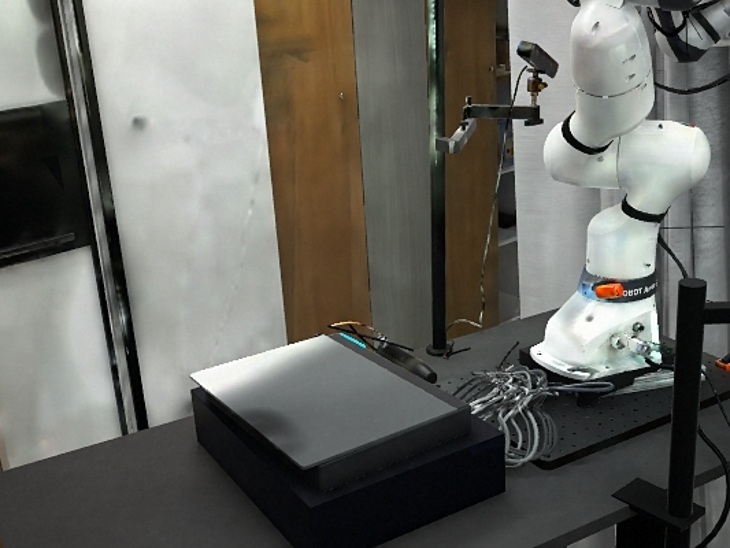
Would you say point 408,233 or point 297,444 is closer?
point 297,444

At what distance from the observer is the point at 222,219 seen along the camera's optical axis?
2.449 m

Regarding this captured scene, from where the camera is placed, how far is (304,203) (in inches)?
109.85

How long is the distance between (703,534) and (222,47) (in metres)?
1.681

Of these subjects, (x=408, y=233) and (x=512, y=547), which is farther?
(x=408, y=233)

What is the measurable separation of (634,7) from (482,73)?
196.3cm

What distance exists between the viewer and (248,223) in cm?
250.6

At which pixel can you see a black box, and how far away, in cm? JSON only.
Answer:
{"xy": [400, 484], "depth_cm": 114.1}

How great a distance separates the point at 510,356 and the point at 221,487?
0.619 meters

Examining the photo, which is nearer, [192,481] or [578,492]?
[578,492]

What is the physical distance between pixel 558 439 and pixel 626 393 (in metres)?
0.192

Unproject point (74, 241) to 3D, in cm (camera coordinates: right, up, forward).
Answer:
(-70.6, 7.8, 218.1)

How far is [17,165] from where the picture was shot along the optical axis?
80.76 inches

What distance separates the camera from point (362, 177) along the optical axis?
2.922m

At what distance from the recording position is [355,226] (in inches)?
115.84

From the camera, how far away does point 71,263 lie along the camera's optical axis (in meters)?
2.202

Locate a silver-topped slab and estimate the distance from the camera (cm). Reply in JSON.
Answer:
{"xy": [328, 387], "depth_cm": 127.8}

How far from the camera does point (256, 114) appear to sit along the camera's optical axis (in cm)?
244.3

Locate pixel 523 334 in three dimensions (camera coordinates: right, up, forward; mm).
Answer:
(311, -119, 1756)
